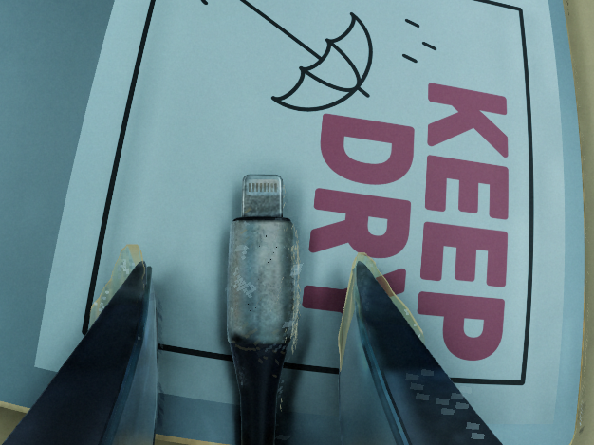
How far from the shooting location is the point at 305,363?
0.307ft

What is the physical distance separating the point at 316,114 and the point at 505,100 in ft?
0.125

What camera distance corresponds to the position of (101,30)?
0.101 m

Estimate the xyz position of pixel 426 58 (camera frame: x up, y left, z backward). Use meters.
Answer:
(0.031, -0.025, -0.108)

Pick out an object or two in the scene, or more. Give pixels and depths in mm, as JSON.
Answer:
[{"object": "charging plug", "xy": [270, 295], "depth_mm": 88}]

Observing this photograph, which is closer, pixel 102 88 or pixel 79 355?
pixel 79 355

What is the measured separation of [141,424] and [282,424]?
0.026 m

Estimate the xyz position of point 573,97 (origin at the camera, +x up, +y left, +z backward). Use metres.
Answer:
(0.024, -0.058, -0.111)

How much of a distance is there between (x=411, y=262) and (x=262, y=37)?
0.049 metres

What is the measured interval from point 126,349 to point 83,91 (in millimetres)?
51

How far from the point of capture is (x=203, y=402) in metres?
0.091

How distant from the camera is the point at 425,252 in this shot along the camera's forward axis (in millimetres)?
100

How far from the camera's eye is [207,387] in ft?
0.298

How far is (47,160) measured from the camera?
3.74 inches

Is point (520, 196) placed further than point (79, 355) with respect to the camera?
Yes

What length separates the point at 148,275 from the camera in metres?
0.085

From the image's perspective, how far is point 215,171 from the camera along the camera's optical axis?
9.8cm
